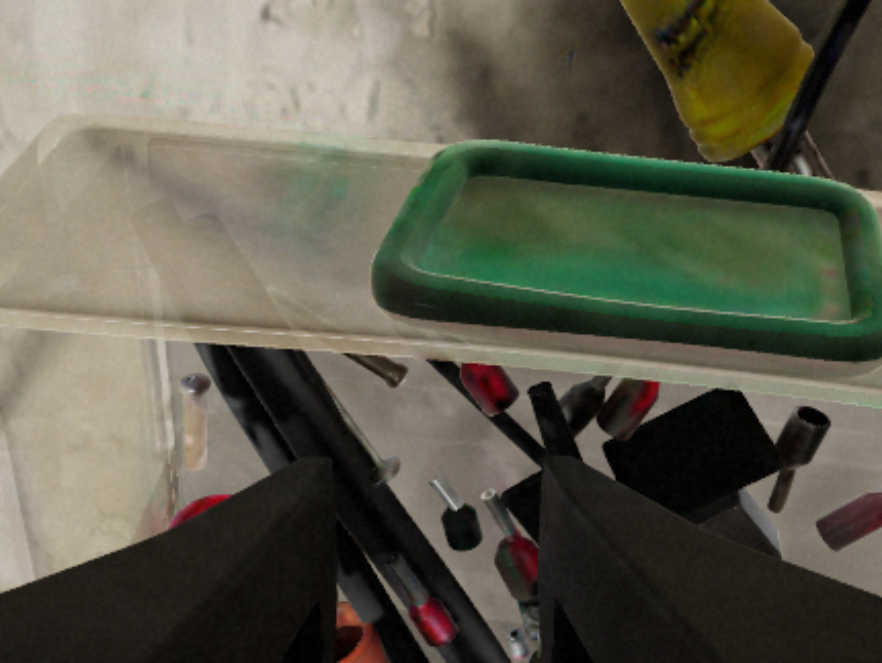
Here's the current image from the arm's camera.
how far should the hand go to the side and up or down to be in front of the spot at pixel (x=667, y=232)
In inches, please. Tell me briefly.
You'd go 0.8 inches to the right and 1.0 inches up.
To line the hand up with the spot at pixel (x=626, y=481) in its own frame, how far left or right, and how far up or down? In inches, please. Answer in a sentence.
The gripper should go 0.9 inches to the right and 0.5 inches down.
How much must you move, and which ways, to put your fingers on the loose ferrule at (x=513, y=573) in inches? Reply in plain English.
Estimate: 0.4 inches to the right, 1.0 inches down and 1.1 inches forward.
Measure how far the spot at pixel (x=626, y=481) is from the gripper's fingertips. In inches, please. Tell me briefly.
Looks like 1.5 inches.
